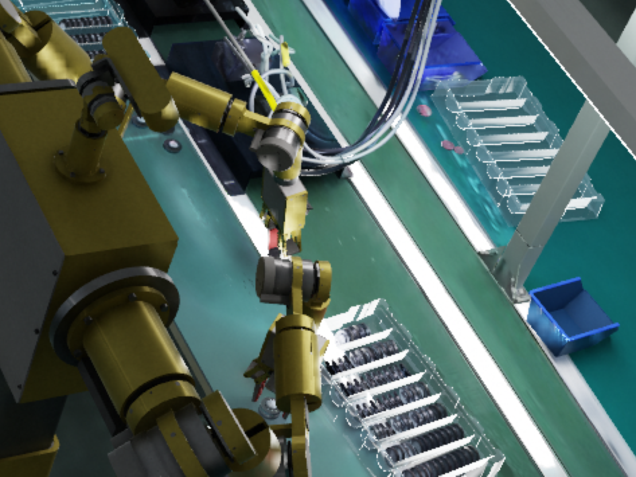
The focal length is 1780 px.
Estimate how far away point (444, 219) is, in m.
3.423
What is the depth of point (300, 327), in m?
2.570
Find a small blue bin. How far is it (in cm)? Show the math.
Location: (560, 323)
Edge pixels: (543, 286), (591, 346)
Size in the image = sqrt((591 - 543)^2 + (346 - 286)^2) = 77 px
Physical size: about 14.3 cm
Distance from the camera = focal length * physical size / size in the image = 1780 * 14.3 / 77 = 330.6 cm
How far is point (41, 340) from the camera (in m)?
2.312
